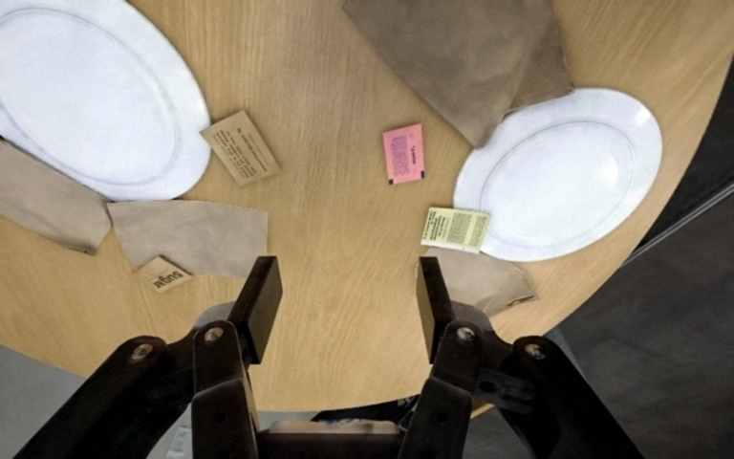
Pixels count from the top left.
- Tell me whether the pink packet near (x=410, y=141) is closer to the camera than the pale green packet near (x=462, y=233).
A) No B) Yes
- B
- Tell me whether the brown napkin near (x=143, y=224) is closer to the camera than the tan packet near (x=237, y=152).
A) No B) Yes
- A
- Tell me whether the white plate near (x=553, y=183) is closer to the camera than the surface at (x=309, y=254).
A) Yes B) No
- A
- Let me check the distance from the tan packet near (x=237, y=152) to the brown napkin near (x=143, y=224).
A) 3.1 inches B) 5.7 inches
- B
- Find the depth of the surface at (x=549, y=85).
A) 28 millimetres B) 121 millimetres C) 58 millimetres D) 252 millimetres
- D
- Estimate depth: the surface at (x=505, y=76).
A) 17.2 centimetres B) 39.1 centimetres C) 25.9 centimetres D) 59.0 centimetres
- C
